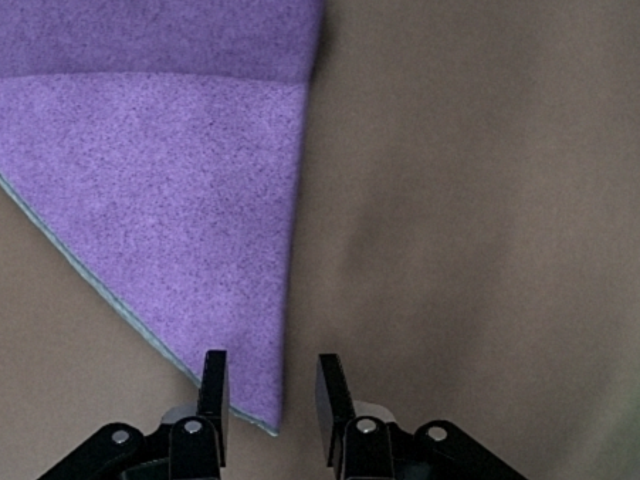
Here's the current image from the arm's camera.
Query: What is the depth value of point (486, 112)? (in inches) Just the number.
Result: 6.4
Query: depth from camera for the purple towel at pixel (135, 161)
(in inches) Just the number.
Result: 5.3
Query: Need the farther of point (633, 460) and point (520, 176) from the camera.
Result: point (633, 460)
Query: For this image, determine the depth of point (507, 60). (in inches) Just the number.
Result: 6.2
Query: What's the straight distance from point (511, 476) over to the purple towel at pixel (135, 161)? (in inches) Just the number.
Result: 6.1
Query: Based on this photo, what's the distance between point (486, 112) and point (520, 176)? (in inches) Just the number.
Result: 1.4
Query: What is the depth value of point (511, 63)? (in inches) Just the number.
Result: 6.2
